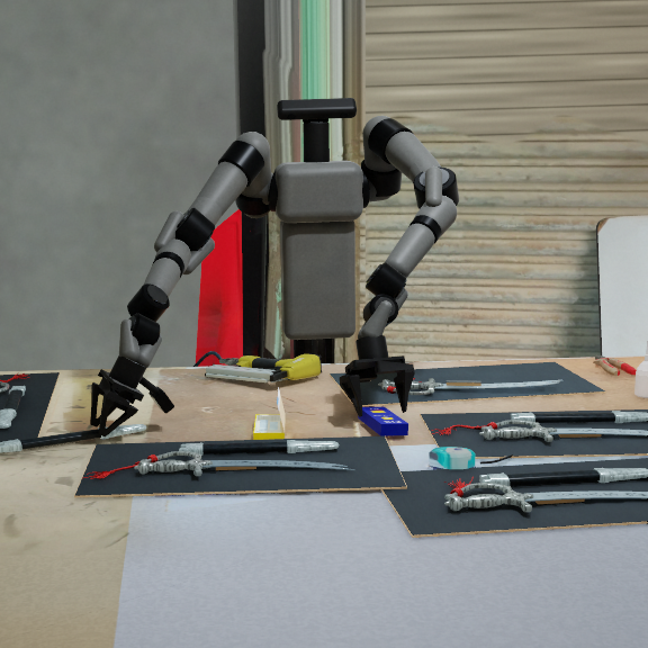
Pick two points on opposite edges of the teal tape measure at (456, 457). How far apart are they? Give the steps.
Actual size: about 7.4 cm
Edges: (428, 457), (474, 457)
Size in pixels = 474 - 428 = 46 px
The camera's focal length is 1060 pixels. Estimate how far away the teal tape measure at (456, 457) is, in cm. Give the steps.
Distance from the camera = focal length * actual size / size in pixels = 1060 * 7.4 / 46 = 170.5 cm
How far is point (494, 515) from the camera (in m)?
1.538
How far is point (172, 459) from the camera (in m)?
1.818
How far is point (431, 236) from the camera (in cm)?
210.1
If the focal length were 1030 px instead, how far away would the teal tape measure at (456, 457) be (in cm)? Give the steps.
Distance from the camera = focal length * actual size / size in pixels = 1030 * 7.4 / 46 = 165.7 cm
